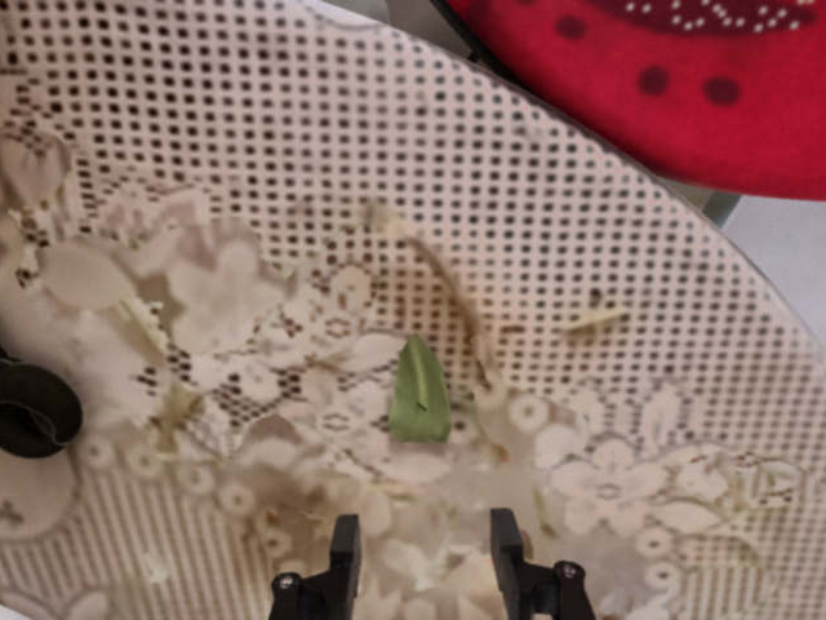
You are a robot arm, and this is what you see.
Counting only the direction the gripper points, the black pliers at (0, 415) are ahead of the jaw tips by 6 cm.
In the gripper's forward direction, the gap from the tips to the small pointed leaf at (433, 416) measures 8 cm.
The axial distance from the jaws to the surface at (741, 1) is 8 cm.
